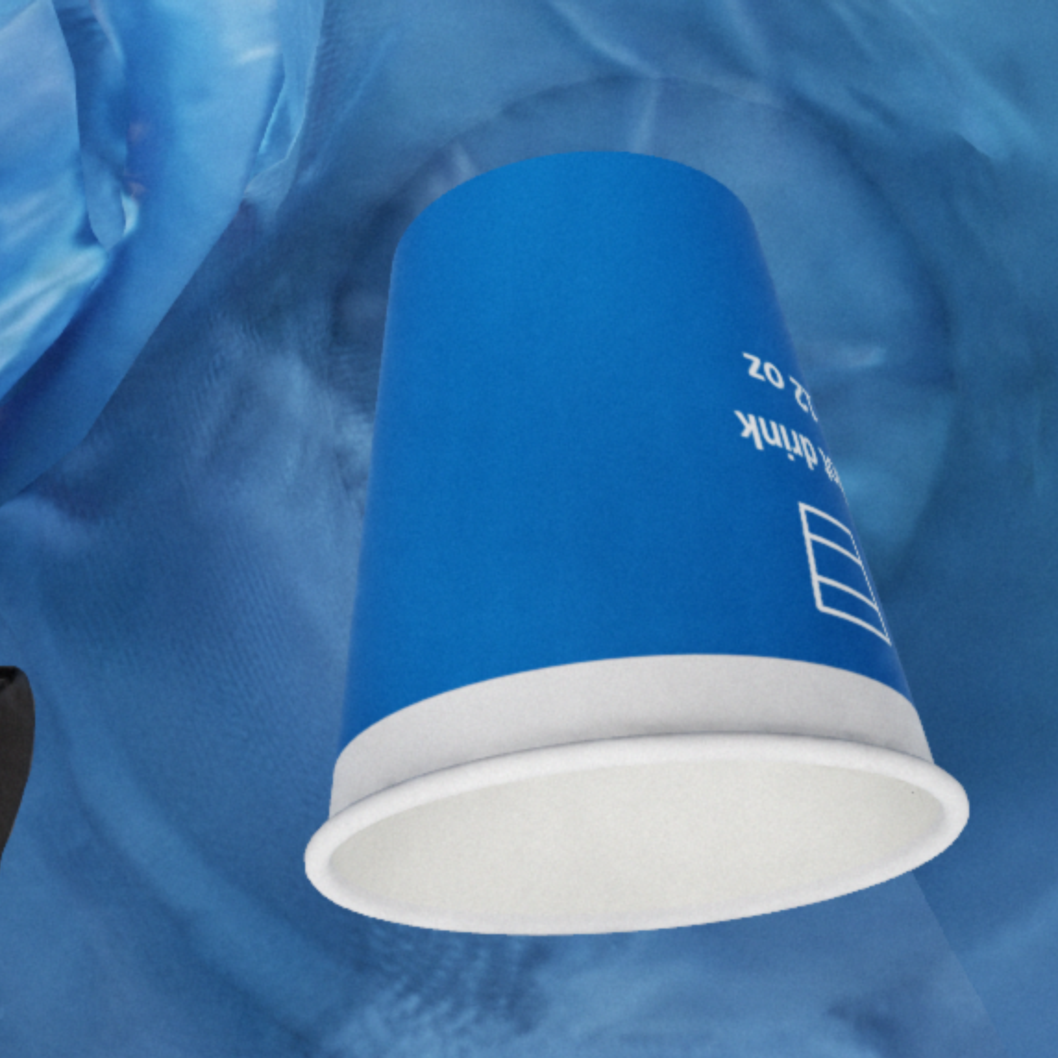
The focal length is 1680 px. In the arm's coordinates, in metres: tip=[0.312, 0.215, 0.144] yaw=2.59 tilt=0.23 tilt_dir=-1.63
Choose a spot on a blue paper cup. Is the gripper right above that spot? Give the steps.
Blue paper cup: pixel (605, 620)
Spot straight below the gripper: (604, 535)
Gap right in the picture ≈ 0.000 m
Gap up in the picture ≈ -0.009 m
Picture right, in the arm's axes = (cos(yaw), sin(yaw)) = (cos(2.59), sin(2.59)) = (-0.852, 0.524)
Picture up, in the arm's axes = (-sin(yaw), cos(yaw)) = (-0.524, -0.852)
Move = gap right · picture right + gap up · picture up = 0.000 · (-0.852, 0.524) + (-0.009) · (-0.524, -0.852) = (0.005, 0.008) m
Target = tip + move = (0.312, 0.215) + (0.005, 0.008) = (0.317, 0.223) m
Distance to move = √(0.005² + 0.008²) = 0.009 m
Lined up (within 0.02 m)? 0.009 < 0.02, so yes
